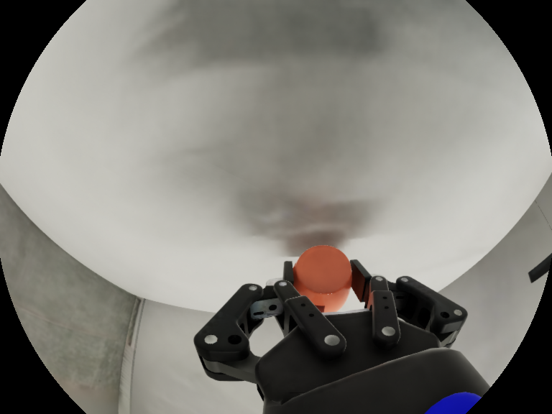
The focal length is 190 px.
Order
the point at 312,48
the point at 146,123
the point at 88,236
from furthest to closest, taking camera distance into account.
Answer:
the point at 88,236
the point at 146,123
the point at 312,48

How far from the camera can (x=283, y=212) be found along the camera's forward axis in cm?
14.5

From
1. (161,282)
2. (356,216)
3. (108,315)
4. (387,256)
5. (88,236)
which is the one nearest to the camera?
(356,216)

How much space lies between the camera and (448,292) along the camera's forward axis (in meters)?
0.43

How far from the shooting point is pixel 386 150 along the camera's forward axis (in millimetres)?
97

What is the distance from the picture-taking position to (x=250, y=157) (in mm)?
109

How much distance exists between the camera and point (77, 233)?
0.23 meters

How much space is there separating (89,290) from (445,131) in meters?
0.99

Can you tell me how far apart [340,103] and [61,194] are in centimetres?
32.7

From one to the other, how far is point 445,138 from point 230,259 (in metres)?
0.23

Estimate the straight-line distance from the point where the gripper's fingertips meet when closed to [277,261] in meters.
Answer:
0.06

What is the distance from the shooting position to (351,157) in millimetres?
104

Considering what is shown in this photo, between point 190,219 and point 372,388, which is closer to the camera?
point 372,388

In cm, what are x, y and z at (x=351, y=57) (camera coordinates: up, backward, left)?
(6.5, -6.2, -3.3)

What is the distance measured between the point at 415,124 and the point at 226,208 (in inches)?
5.48

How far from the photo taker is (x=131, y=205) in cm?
15.0

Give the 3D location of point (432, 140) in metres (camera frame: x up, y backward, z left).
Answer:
(0.041, -0.086, -0.095)

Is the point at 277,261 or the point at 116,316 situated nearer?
the point at 277,261

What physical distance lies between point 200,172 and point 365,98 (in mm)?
106

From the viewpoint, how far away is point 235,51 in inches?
2.50

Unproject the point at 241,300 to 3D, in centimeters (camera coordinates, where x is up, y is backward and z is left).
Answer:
(-5.1, -9.6, 1.9)

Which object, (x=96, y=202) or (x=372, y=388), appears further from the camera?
(x=96, y=202)

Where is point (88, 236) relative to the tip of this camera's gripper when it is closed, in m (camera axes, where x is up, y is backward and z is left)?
(0.002, -0.066, 0.377)

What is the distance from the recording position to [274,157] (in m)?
0.11

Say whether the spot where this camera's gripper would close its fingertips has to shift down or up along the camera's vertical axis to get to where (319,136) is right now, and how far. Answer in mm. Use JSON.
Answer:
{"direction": "up", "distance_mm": 91}

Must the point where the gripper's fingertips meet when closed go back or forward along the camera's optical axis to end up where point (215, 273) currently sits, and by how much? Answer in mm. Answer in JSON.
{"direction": "forward", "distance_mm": 98}

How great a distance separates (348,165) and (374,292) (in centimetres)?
7.5
